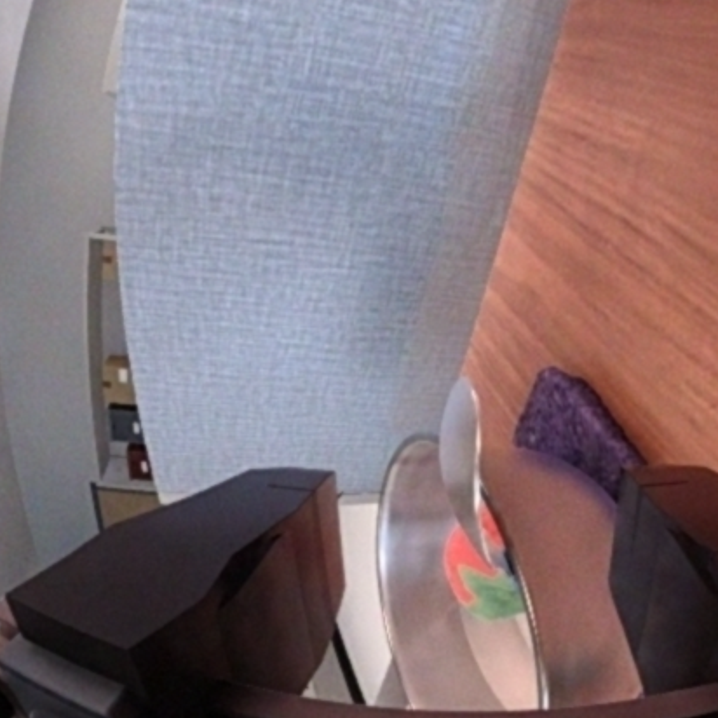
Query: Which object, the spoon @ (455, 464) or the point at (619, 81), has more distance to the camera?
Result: the point at (619, 81)
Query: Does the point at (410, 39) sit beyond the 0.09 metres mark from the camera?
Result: yes
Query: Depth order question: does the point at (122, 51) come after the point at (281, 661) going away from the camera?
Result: yes
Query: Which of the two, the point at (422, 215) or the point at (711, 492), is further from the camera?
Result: the point at (422, 215)
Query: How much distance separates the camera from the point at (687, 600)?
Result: around 0.038 metres
